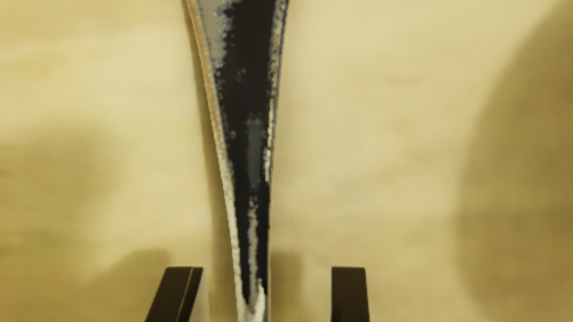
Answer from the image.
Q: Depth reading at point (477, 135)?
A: 0.151 meters.
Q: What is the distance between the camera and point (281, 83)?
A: 0.147 meters.
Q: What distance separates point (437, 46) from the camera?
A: 0.142 meters.
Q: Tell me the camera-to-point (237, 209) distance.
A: 0.148 meters.
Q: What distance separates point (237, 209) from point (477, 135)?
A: 0.051 meters.
